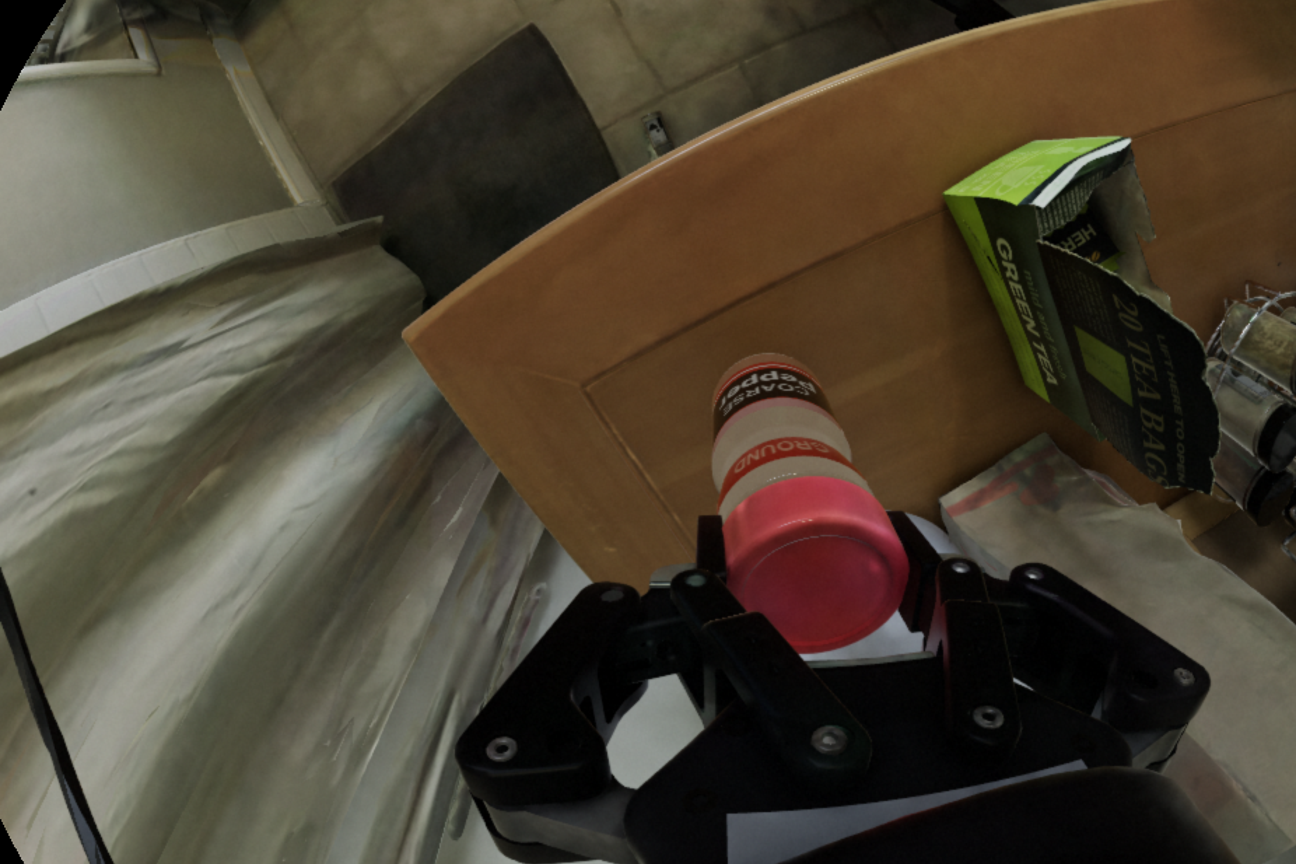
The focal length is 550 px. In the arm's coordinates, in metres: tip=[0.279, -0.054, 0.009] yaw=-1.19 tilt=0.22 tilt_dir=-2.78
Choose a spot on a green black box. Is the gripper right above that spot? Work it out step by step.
Green black box: at (1093, 342)
Going straight down, the gripper lands at: (768, 406)
Gap right in the image ≈ 0.128 m
Gap up in the image ≈ 0.058 m
Image right, in the arm's axes = (cos(yaw), sin(yaw)) = (cos(-1.19), sin(-1.19)) = (0.372, -0.928)
Image up, in the arm's axes = (-sin(yaw), cos(yaw)) = (0.928, 0.372)
Move = gap right * image right + gap up * image up = 0.128 * (0.372, -0.928) + 0.058 * (0.928, 0.372) = (0.101, -0.097) m
Target = tip + move = (0.279, -0.054) + (0.101, -0.097) = (0.380, -0.151) m
Length of the move = sqrt(0.101^2 + (-0.097)^2) = 0.140 m
Lined up (within 0.02 m)? 0.140 >= 0.02, so no
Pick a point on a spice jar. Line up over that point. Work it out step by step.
Spice jar: at (1289, 364)
Going straight down, the gripper lands at: (768, 406)
Gap right in the image ≈ 0.331 m
Gap up in the image ≈ 0.057 m
Image right, in the arm's axes = (cos(yaw), sin(yaw)) = (cos(-1.19), sin(-1.19)) = (0.372, -0.928)
Image up, in the arm's axes = (-sin(yaw), cos(yaw)) = (0.928, 0.372)
Move = gap right * image right + gap up * image up = 0.331 * (0.372, -0.928) + 0.057 * (0.928, 0.372) = (0.176, -0.286) m
Target = tip + move = (0.279, -0.054) + (0.176, -0.286) = (0.455, -0.340) m
Length of the move = sqrt(0.176^2 + (-0.286)^2) = 0.336 m
Lined up to begin with (within 0.02 m)? 0.336 >= 0.02, so no
